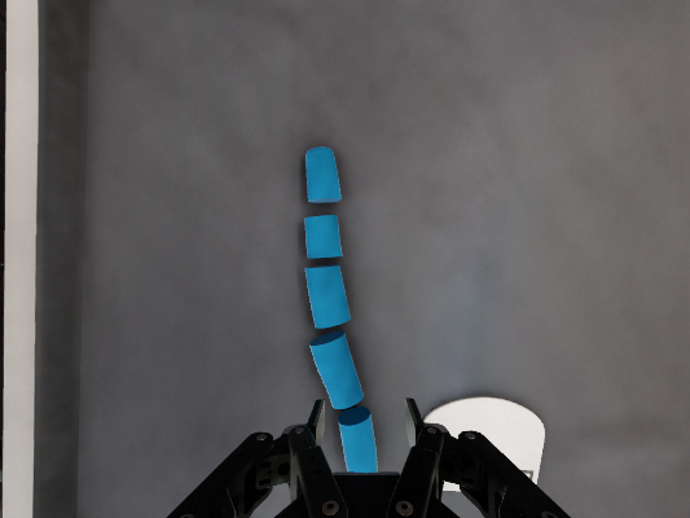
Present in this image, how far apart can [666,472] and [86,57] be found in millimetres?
643

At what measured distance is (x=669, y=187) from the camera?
0.23 metres

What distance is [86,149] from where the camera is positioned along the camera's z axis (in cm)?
23.4

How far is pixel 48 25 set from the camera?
0.688ft

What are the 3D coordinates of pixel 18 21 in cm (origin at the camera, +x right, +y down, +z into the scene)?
(-25.5, -18.7, 23.2)

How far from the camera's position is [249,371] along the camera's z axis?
0.805 ft

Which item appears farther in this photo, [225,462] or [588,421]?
[588,421]

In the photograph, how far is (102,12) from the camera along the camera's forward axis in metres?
0.23

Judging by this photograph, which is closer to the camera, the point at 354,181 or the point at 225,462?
the point at 225,462

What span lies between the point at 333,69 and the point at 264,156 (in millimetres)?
93

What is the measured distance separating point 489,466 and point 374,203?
0.617ft

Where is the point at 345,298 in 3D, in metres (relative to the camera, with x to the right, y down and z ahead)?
(0.001, 0.033, 0.225)

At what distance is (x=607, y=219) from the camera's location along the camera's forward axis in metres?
0.24

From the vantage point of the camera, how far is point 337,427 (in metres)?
0.25

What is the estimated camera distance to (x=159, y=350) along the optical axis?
24.4 centimetres

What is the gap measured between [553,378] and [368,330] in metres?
0.18

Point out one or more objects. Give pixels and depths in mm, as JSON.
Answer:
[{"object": "blue cylinder", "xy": [347, 420], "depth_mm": 231}]
